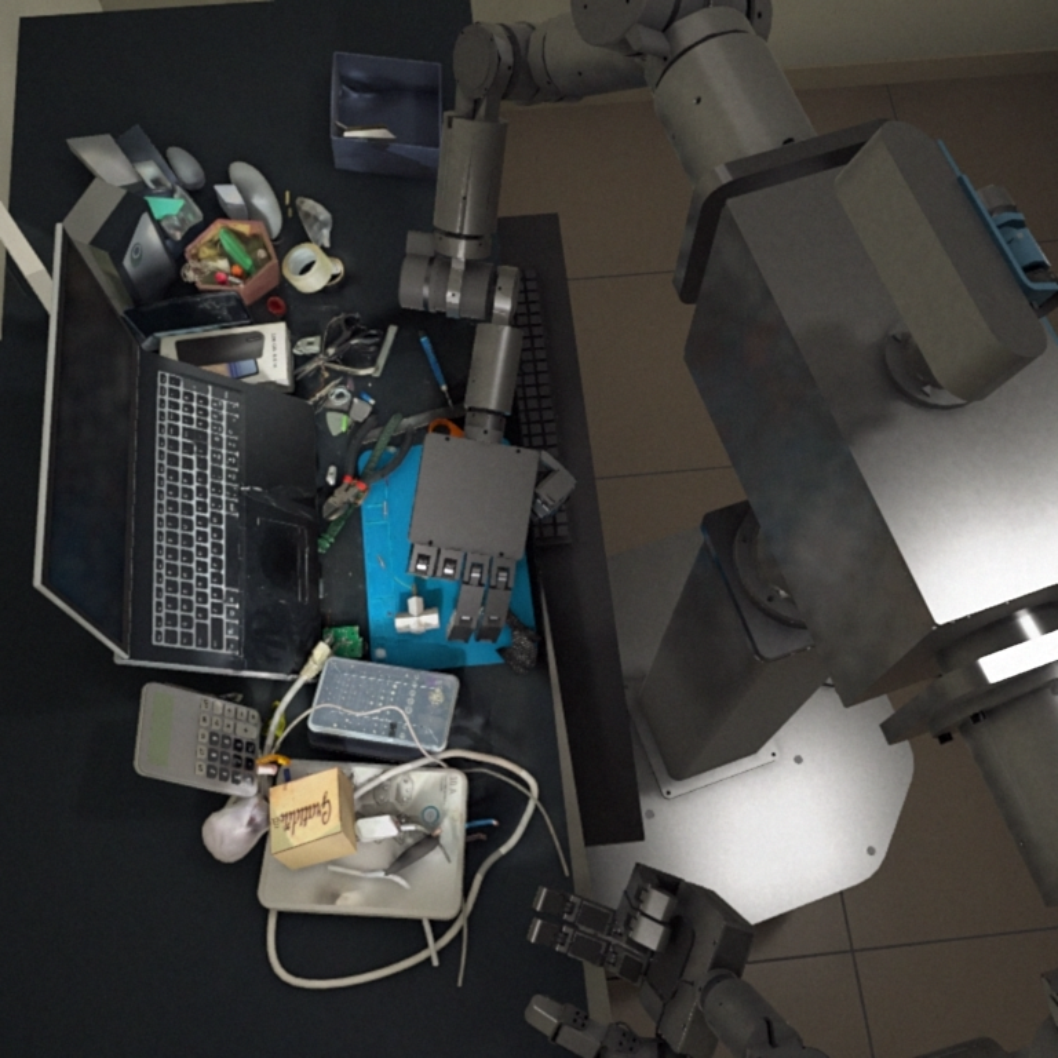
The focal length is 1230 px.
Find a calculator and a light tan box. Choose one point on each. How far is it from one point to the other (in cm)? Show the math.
Calculator: at (201, 725), depth ≈ 133.9 cm
Light tan box: at (306, 825), depth ≈ 129.2 cm
Difference in the image plane ≈ 15.6 cm
Depth difference = 133.9 - 129.2 = 4.7 cm
Straight-line distance = sqrt(difference in the image plane^2 + depth difference^2) = sqrt(15.6^2 + 4.7^2) = 16.3 cm
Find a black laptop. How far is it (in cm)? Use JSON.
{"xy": [149, 506], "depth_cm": 137.7}
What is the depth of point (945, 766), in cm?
218.2
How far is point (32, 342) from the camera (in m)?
1.618
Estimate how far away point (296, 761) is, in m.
1.387
